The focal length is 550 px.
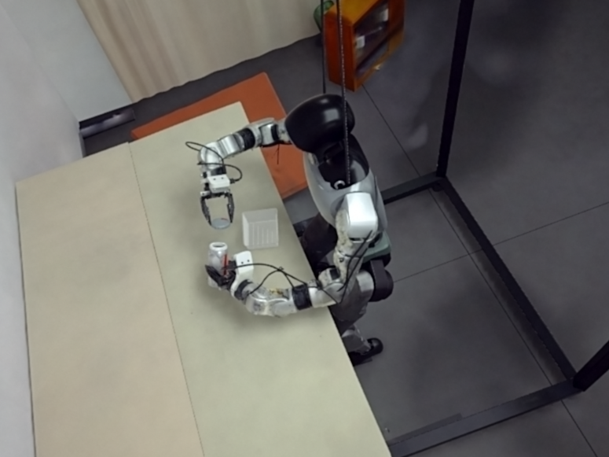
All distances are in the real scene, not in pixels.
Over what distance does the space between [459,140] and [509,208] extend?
0.417m

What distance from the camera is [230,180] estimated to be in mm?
1354

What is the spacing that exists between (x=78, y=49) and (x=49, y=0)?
0.283m

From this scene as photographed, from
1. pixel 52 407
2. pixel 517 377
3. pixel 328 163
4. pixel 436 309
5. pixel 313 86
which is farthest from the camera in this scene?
pixel 313 86

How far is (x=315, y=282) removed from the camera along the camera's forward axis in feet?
4.353

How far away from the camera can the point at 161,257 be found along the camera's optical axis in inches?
61.27

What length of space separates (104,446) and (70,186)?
0.851 meters

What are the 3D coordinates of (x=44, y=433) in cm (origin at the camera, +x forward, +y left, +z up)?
(132.1, 65.1, -51.3)

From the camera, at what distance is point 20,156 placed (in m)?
1.937

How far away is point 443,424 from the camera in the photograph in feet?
6.510

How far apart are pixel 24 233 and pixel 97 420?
677 mm

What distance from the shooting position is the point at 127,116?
2975 millimetres

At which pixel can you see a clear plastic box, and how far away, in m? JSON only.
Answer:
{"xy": [256, 228], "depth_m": 1.569}

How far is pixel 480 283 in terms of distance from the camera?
2249 mm

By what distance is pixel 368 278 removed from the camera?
1.553 metres

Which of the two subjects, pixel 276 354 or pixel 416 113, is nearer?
pixel 276 354

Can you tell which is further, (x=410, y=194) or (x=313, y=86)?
(x=313, y=86)

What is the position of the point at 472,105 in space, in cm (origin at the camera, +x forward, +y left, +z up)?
(273.4, -79.1, 58.7)
